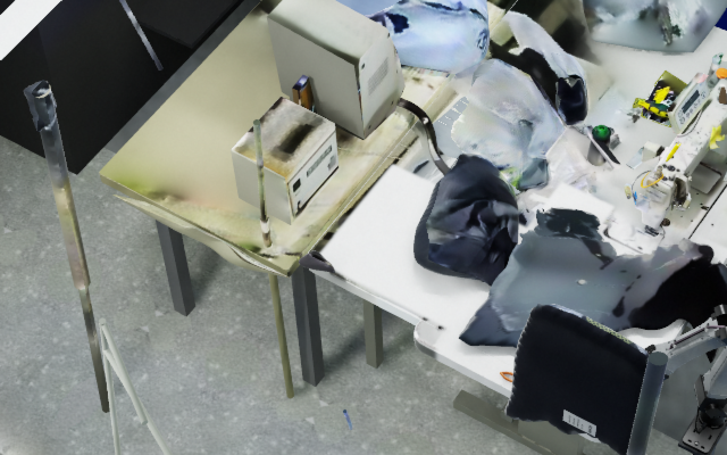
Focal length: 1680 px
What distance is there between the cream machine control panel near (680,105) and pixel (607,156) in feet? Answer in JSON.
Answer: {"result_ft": 0.9}
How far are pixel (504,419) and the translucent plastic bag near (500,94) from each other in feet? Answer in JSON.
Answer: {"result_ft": 3.2}
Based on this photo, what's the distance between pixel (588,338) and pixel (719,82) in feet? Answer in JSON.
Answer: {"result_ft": 4.0}
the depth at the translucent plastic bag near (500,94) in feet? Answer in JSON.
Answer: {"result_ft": 15.7}
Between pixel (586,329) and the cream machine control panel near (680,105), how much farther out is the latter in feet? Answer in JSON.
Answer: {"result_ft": 2.6}
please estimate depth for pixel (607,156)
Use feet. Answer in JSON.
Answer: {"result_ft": 15.0}
